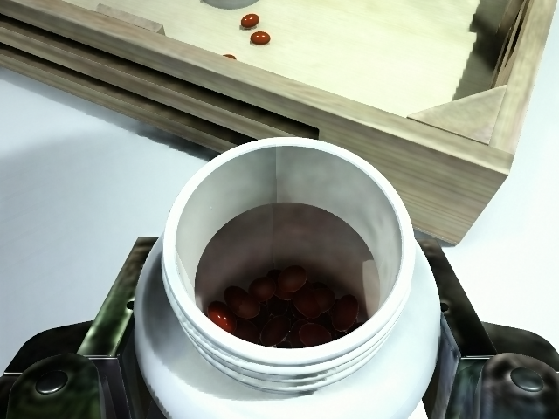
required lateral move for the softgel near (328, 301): right
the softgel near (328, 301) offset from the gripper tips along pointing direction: 1 centimetre
